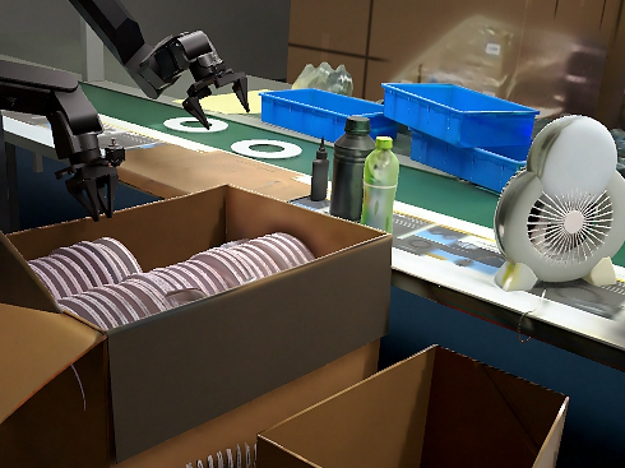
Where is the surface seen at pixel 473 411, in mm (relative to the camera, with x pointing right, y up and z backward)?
(282, -310, -1387)

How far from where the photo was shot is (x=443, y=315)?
3118mm

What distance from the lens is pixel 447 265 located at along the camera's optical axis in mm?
1464

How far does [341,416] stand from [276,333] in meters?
0.167

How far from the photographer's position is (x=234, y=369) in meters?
1.185

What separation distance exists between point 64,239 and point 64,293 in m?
0.193

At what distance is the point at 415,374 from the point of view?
1.383 meters

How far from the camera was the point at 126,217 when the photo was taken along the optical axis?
150.3cm

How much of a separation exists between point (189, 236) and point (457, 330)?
1.614 metres

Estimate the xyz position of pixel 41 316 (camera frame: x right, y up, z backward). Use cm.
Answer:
(-36.9, -11.3, -107.3)

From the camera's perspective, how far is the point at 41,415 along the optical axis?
1189 millimetres

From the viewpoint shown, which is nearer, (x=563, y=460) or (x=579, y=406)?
(x=563, y=460)

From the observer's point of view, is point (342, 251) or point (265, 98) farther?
point (265, 98)

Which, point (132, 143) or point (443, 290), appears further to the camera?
point (132, 143)

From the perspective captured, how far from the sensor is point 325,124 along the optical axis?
2341 millimetres

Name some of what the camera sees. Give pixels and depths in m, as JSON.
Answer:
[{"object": "small black glue bottle", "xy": [320, 170], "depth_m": 1.761}, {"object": "green drink bottle", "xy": [387, 175], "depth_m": 1.498}, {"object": "blue plastic bin", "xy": [426, 107], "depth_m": 2.071}, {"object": "white desk fan", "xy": [560, 199], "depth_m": 1.349}]

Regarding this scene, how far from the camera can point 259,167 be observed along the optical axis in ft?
6.605

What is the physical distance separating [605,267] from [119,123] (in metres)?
1.539
